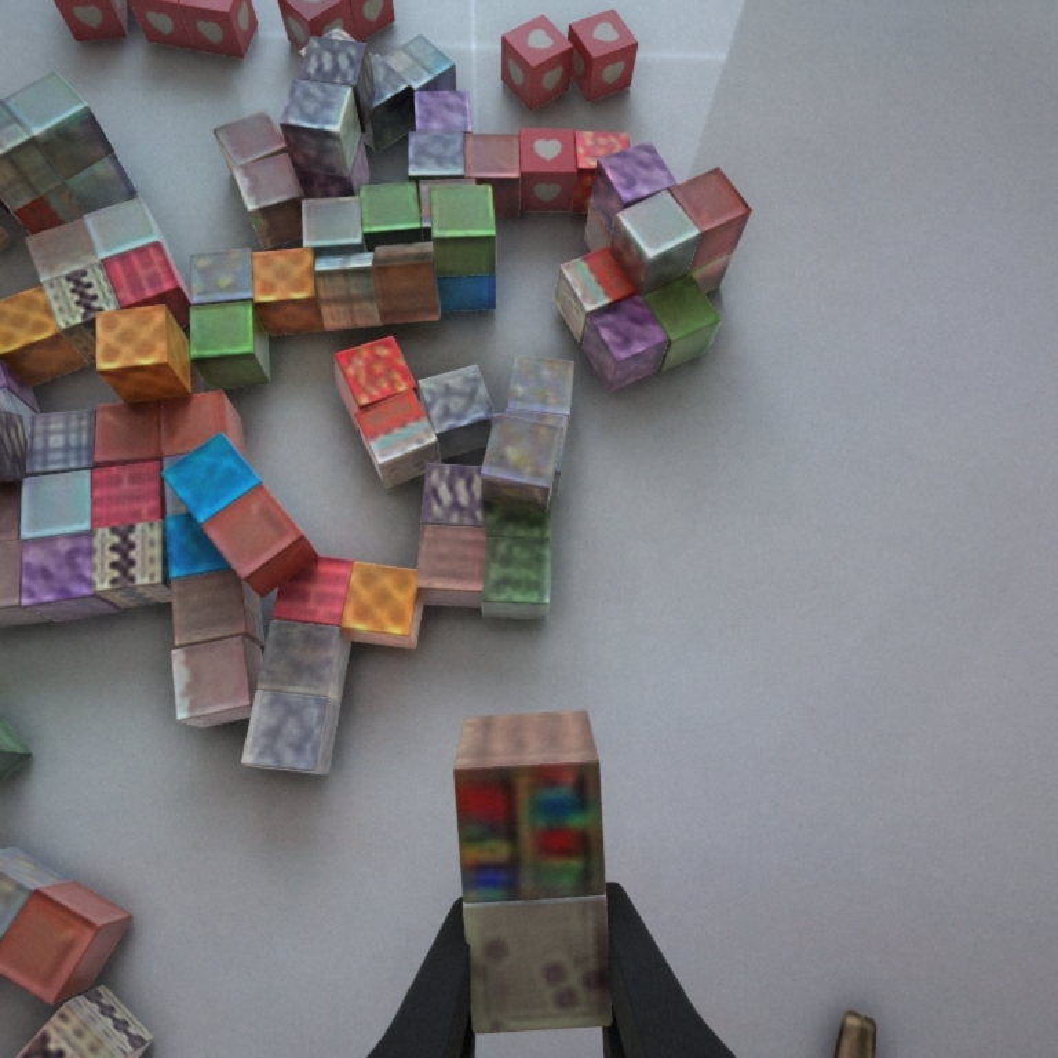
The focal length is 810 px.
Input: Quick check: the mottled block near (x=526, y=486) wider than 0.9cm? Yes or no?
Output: Yes.
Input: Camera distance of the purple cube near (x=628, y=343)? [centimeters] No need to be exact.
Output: 27cm.
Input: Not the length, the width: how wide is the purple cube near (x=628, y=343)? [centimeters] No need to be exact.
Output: 3cm.
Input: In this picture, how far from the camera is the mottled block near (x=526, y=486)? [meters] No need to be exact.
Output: 0.23m.
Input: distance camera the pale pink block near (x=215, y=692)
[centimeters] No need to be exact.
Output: 22cm.
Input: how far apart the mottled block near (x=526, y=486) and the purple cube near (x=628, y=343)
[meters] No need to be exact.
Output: 0.07m.
